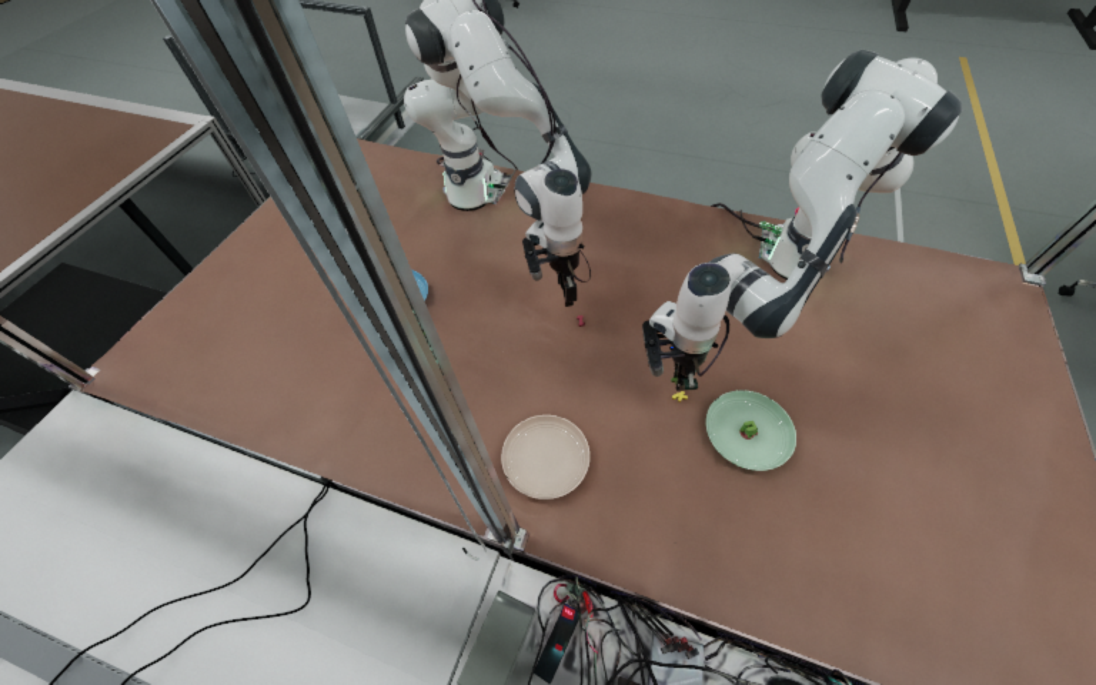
Side to side, the width of the white plate at (551, 471) is about 19.9 cm.
